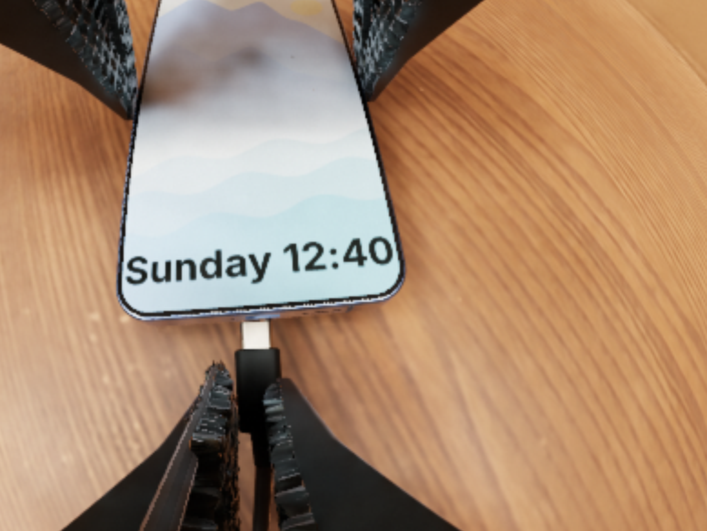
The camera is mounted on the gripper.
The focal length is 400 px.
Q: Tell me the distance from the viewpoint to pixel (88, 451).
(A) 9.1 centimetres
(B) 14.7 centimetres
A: (A) 9.1 centimetres
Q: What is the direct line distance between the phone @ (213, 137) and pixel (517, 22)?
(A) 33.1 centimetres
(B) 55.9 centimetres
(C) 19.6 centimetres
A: (C) 19.6 centimetres
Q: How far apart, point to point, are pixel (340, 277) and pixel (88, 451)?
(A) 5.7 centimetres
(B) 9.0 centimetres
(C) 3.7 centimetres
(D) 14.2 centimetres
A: (B) 9.0 centimetres
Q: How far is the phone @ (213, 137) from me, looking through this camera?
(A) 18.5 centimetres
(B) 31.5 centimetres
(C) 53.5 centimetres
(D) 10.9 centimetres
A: (D) 10.9 centimetres
